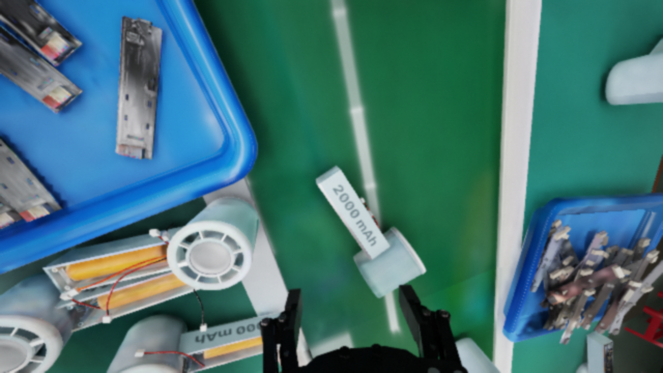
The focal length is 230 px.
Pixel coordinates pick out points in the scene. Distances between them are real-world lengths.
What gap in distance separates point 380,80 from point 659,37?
15.20 inches

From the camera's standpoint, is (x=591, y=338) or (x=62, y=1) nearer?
(x=62, y=1)

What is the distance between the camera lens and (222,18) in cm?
18.0

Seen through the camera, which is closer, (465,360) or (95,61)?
(95,61)

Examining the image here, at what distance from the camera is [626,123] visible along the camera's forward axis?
0.323 metres

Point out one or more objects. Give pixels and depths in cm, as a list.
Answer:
- circuit board [147,53]: 15.7 cm

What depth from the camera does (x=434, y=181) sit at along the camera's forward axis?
277mm

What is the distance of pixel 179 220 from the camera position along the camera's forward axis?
0.212 meters

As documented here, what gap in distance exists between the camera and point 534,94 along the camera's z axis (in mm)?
270

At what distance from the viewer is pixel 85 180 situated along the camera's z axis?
172mm

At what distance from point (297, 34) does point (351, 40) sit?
1.93 inches

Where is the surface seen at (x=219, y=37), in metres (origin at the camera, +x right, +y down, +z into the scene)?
(-0.090, -0.120, 0.183)

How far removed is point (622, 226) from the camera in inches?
14.29

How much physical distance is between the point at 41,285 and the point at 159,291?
7.9cm

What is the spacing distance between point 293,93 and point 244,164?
3.34 inches

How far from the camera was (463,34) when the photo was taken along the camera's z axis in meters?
0.232

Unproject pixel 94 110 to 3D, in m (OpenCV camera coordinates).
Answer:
(-0.167, -0.054, 0.161)

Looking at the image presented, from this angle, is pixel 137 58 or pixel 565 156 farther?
pixel 565 156
